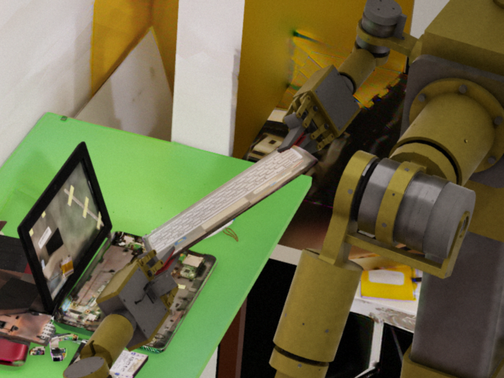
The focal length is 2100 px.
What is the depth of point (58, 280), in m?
3.36
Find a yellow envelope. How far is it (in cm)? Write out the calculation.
Location: (376, 281)
Endpoints: (360, 283), (411, 283)
Size in pixels = 411 − 360 = 51 px
Real size ≈ 9.6 cm
Distance from the camera = focal length × real size ÷ size in pixels = 2100 × 9.6 ÷ 51 = 395.3 cm
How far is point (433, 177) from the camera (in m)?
2.61
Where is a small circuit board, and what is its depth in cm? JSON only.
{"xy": [61, 354], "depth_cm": 327.0}
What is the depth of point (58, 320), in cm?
333.4
